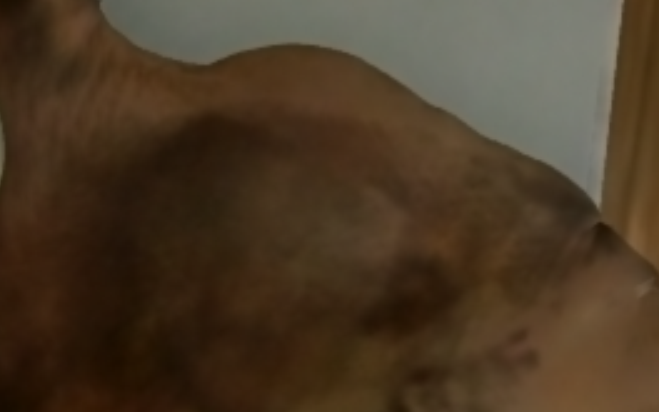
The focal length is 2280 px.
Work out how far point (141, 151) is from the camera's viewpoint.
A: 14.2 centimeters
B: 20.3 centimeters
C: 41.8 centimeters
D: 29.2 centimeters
D
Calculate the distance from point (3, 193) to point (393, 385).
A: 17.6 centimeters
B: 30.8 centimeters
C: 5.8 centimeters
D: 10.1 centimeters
C
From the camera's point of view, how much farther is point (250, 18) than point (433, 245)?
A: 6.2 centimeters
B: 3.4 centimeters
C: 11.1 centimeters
A
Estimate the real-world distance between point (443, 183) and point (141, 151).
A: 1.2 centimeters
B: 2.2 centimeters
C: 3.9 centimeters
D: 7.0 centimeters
C
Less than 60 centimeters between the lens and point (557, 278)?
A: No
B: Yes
B
